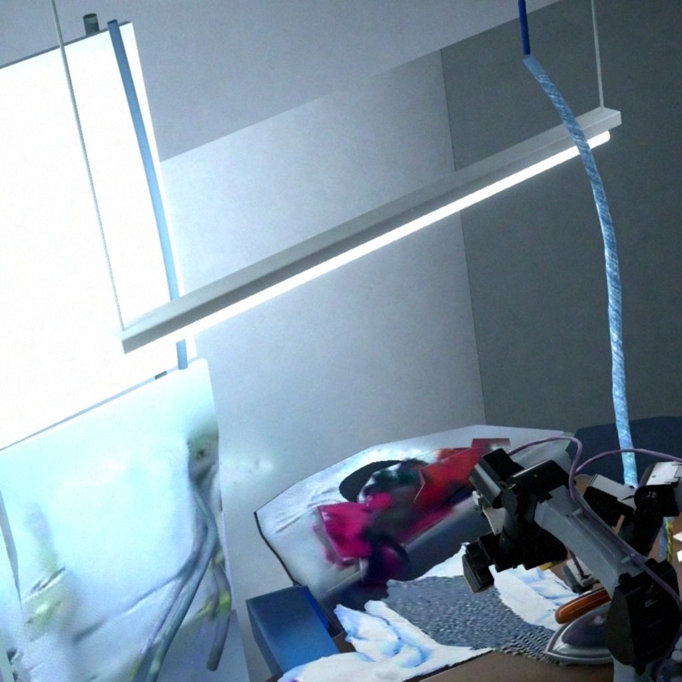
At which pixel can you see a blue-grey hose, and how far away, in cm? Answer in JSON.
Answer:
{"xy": [162, 228], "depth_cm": 317.9}

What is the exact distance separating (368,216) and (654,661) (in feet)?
2.786

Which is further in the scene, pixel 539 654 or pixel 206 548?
pixel 206 548

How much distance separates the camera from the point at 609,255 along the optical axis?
3.282m

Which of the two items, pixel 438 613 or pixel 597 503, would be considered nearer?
pixel 597 503

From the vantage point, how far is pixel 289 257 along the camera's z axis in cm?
295.8

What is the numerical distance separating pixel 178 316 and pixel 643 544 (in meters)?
0.789

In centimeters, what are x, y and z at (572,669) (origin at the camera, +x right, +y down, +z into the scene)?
(36.6, 52.0, 306.2)

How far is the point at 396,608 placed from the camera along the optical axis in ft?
11.286

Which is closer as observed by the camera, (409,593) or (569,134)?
(569,134)

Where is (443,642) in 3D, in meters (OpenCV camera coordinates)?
(0.172, 0.507, 3.257)

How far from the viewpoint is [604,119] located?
329.7 cm

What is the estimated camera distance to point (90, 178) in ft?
8.855

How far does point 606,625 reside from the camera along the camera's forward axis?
8.616 feet

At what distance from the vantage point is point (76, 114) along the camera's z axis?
2.657 metres

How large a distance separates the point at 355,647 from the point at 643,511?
2.115 ft

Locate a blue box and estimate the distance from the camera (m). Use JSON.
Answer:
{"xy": [295, 612], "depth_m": 3.411}

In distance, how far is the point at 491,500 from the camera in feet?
9.174

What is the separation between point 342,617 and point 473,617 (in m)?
0.231
